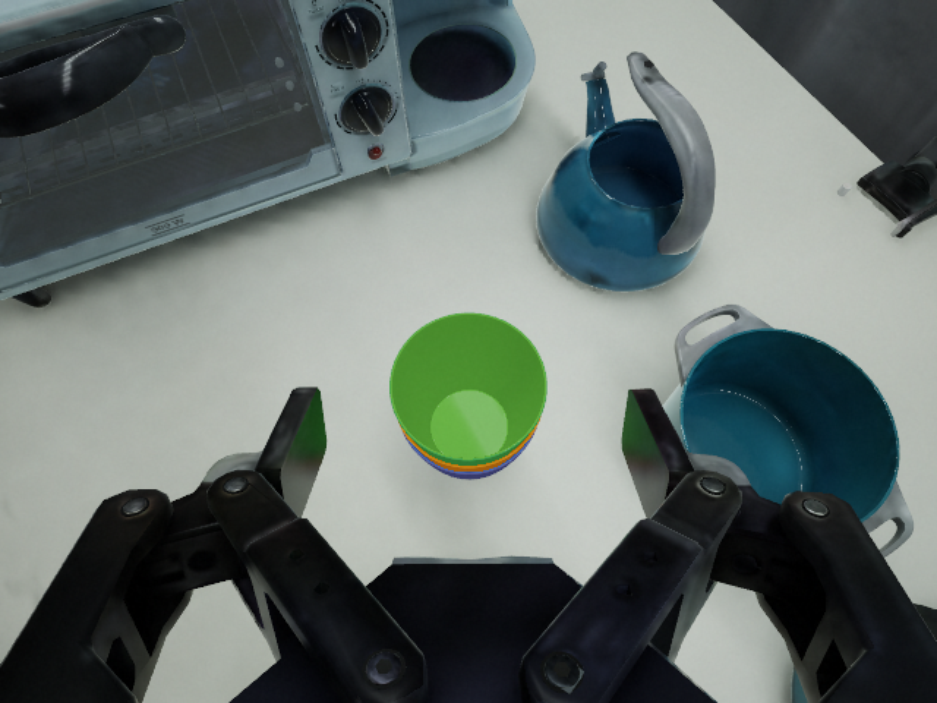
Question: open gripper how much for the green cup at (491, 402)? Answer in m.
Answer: About 0.081 m

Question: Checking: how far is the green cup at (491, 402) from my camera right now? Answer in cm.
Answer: About 37.0 cm

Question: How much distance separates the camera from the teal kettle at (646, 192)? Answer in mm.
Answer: About 471 mm

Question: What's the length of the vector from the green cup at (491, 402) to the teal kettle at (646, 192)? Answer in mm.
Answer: About 227 mm

